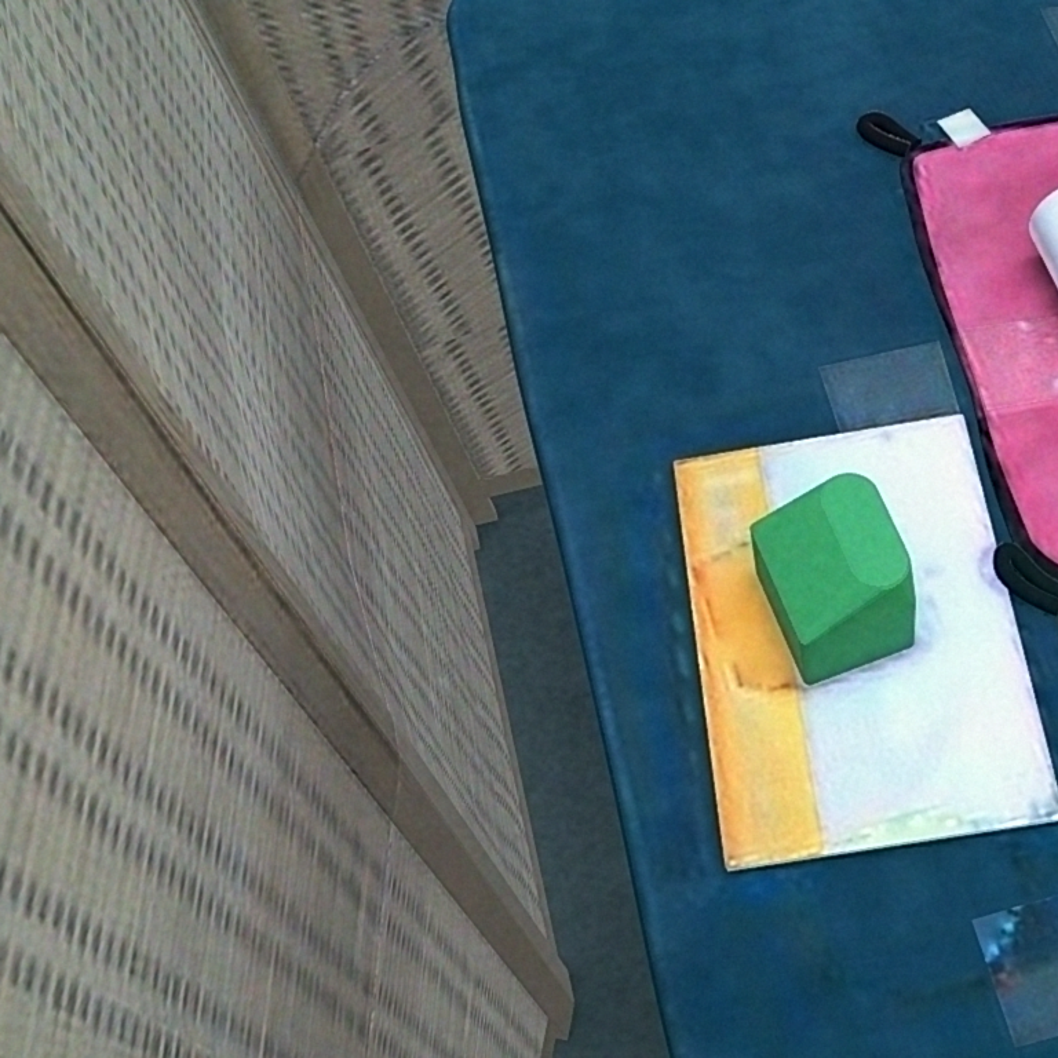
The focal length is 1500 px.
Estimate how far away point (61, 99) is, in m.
0.615
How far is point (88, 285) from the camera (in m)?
0.536
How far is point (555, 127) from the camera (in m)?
0.871
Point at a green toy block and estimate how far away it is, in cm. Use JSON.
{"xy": [821, 610], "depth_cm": 62.8}
